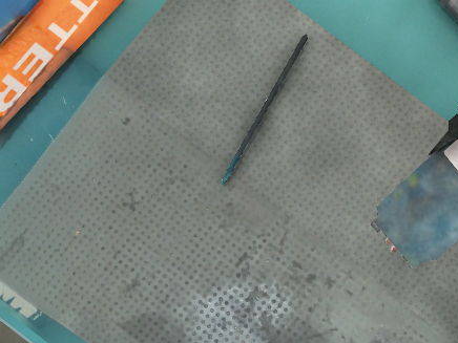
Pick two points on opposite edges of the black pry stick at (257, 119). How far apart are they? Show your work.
Real size ≈ 11.2 cm
Endpoints: (221, 184), (306, 34)
Size in the image = sqrt((306 - 221)^2 + (184 - 34)^2) = 172 px
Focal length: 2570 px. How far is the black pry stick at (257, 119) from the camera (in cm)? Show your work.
Distance = focal length * real size / size in the image = 2570 * 11.2 / 172 = 167.3 cm
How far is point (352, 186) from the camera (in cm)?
163.4
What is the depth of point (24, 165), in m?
1.639
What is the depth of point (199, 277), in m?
1.621
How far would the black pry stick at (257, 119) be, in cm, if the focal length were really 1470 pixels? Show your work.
Distance = focal length * real size / size in the image = 1470 * 11.2 / 172 = 95.7 cm
